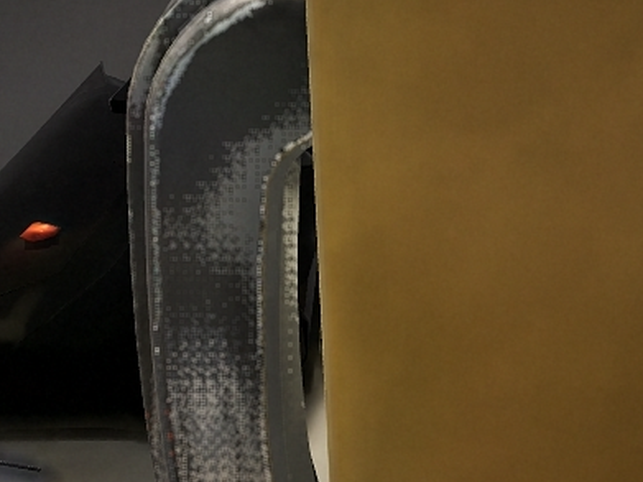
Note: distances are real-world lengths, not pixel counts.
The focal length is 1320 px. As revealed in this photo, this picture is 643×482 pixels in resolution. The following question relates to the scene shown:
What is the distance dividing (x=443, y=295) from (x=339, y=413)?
0.041ft

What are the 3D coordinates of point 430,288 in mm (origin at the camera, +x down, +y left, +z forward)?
(3, -7, 86)

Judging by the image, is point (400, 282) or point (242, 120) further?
point (242, 120)

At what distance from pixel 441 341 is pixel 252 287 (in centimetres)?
5.2

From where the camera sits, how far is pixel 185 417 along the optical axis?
0.485ft

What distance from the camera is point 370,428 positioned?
0.304 ft

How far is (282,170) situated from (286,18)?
0.016 metres

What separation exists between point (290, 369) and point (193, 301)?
0.059 ft

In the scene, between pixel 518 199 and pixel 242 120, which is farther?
pixel 242 120

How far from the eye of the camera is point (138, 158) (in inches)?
5.35

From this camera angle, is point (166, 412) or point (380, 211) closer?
point (380, 211)

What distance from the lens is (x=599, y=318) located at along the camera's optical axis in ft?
0.281

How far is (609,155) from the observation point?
0.262ft

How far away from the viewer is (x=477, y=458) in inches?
3.65

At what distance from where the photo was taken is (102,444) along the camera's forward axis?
1.521 metres

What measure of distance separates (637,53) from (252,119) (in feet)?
0.190

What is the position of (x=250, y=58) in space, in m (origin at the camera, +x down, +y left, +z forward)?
(-0.017, 0.007, 0.125)

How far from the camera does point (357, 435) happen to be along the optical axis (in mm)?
93

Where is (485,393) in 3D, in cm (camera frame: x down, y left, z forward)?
(1.0, -1.1, 9.0)

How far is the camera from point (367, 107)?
8.0 centimetres
